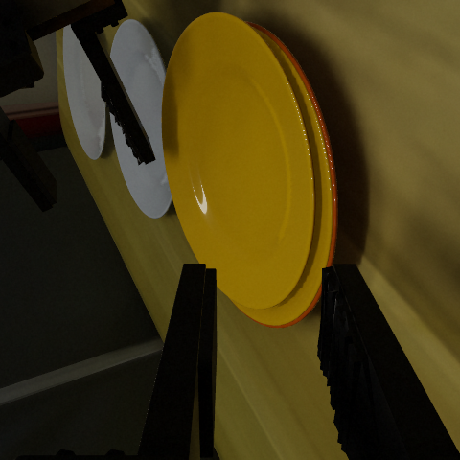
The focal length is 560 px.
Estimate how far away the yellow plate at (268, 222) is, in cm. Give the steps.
Physical span ≈ 14.2 cm
Edge pixels: (209, 12), (268, 308)
Span in the image = √((268 − 209)² + (308 − 12)²) = 302 px
Depth = focal length × physical span ÷ span in the image = 560 × 14.2 ÷ 302 = 26.3 cm
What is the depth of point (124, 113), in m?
0.302
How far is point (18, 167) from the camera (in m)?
0.304
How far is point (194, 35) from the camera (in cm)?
27.8
